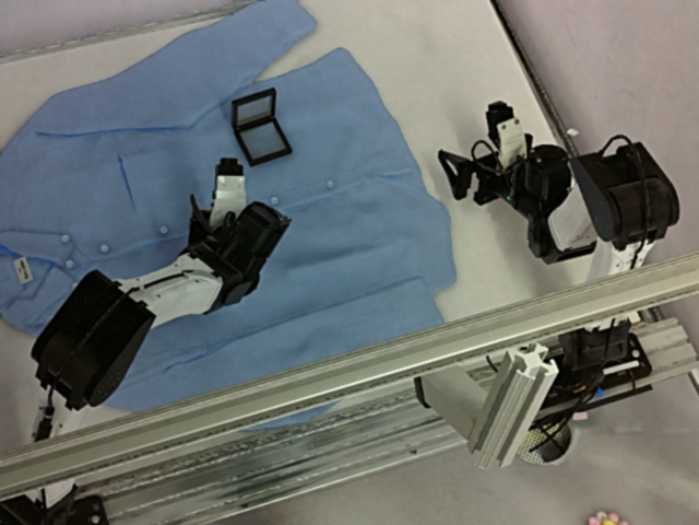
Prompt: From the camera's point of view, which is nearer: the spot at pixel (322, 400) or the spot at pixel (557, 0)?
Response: Should be the spot at pixel (322, 400).

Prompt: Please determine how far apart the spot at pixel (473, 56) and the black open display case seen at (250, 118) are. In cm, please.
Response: Best guess: 39cm.

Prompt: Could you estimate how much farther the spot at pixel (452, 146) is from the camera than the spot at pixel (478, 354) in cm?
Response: It's 121cm deeper.

